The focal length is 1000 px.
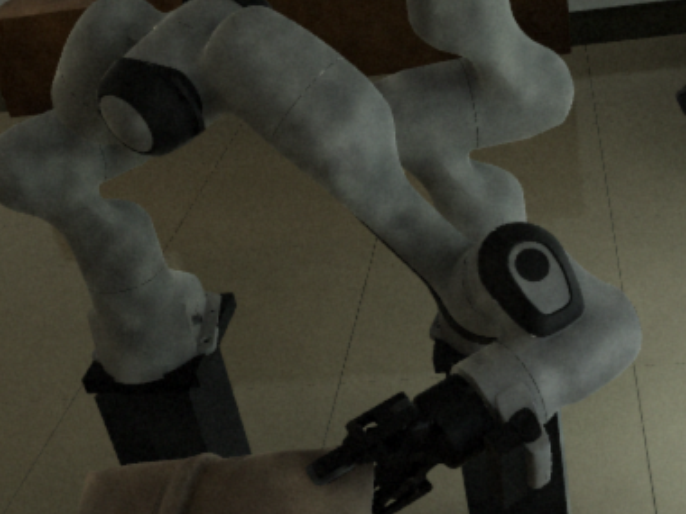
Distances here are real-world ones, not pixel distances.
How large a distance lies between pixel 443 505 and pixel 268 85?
3.199ft

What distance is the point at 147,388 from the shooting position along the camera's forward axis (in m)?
1.42

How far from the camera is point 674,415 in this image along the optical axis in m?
1.74

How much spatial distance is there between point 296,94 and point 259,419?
116.0 cm

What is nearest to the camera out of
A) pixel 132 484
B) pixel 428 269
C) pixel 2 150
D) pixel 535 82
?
pixel 132 484

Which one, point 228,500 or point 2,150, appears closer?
point 228,500

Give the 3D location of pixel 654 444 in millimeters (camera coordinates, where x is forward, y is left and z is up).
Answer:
(1689, -533, -321)

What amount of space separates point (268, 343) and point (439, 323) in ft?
2.96

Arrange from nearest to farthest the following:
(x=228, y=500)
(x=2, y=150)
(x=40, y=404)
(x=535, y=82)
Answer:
1. (x=228, y=500)
2. (x=535, y=82)
3. (x=2, y=150)
4. (x=40, y=404)

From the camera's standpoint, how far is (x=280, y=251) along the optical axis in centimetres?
253.7

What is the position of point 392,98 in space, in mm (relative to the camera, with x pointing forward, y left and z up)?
(1138, -57, 182)

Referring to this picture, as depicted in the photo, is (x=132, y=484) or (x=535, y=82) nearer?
(x=132, y=484)

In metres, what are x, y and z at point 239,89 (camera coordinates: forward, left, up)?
(0.924, 0.095, 0.155)

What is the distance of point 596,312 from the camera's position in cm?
91.2

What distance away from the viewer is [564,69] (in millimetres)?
1147

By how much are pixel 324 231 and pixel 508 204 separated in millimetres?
1407

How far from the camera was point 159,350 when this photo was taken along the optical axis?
54.88 inches

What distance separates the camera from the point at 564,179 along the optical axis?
2588 mm

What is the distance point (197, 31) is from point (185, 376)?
0.57 m

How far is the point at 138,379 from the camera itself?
55.13 inches

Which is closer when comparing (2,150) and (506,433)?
(506,433)

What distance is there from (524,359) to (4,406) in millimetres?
1569

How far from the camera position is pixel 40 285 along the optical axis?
8.593ft
